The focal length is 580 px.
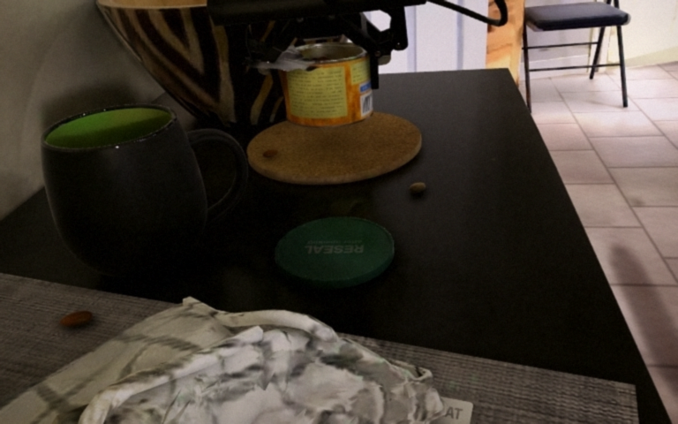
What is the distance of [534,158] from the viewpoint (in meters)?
0.548

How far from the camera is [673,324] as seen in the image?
1405 mm

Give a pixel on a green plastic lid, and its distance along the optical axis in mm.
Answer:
(336,252), 419 mm

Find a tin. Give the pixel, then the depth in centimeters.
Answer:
(328, 100), 51.8 centimeters

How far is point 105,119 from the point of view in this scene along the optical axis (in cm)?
43.3

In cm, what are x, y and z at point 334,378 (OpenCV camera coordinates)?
(-0.2, 7.0, 24.4)

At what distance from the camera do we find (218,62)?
0.598 metres

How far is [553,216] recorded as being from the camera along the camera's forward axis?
451 millimetres

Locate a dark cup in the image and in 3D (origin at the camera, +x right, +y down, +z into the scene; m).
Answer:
(126, 212), at (-0.135, 0.000, 0.371)

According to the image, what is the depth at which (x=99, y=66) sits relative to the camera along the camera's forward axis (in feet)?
2.279

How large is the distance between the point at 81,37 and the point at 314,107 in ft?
1.052

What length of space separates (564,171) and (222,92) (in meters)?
1.820

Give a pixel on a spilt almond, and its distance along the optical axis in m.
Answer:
(86, 316), 0.375 m

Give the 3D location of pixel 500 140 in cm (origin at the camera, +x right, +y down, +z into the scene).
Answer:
(16.5, -7.3, 59.3)

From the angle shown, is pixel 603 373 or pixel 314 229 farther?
pixel 314 229

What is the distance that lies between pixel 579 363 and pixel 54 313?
33.1 cm

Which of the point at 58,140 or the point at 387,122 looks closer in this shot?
the point at 58,140

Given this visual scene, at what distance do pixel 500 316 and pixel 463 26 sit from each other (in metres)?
1.407

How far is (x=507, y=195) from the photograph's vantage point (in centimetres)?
48.8

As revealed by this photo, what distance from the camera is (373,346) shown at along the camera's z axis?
13.23 inches
